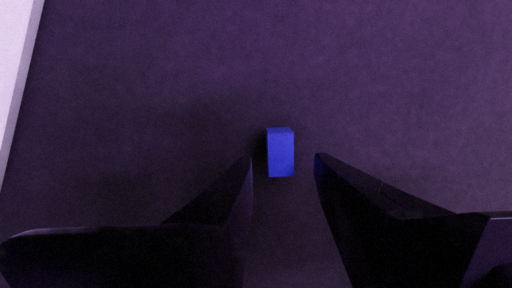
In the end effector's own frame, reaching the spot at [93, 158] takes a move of 104 millimeters left, 13 millimeters down and 33 millimeters forward.
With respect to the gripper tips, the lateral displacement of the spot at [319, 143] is 25 millimeters right.
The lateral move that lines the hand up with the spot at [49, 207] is 134 millimeters left.
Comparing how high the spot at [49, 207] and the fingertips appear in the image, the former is lower.
